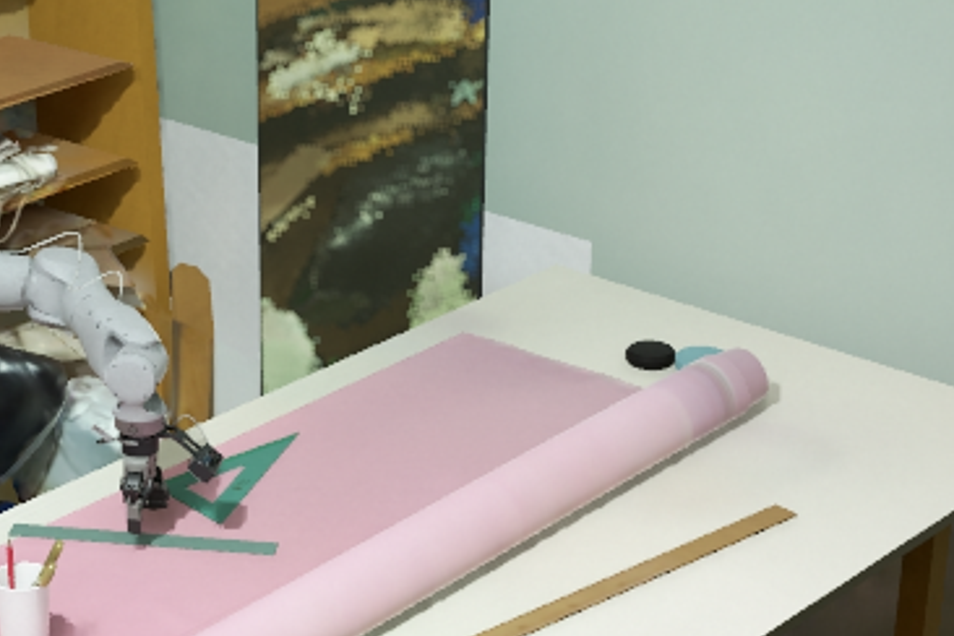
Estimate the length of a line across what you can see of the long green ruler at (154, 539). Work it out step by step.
Actual size ≈ 41.5 cm
Endpoints: (10, 529), (275, 549)
Size in pixels = √((275 - 10)² + (549 - 529)²) = 266 px
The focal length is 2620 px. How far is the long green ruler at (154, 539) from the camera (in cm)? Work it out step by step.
Distance from the camera = focal length × actual size / size in pixels = 2620 × 41.5 / 266 = 408.8 cm
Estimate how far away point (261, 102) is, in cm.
544.3
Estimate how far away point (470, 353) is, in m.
4.655
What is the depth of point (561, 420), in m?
4.396
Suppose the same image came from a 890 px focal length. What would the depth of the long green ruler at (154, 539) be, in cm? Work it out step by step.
Distance from the camera = focal length × actual size / size in pixels = 890 × 41.5 / 266 = 138.9 cm
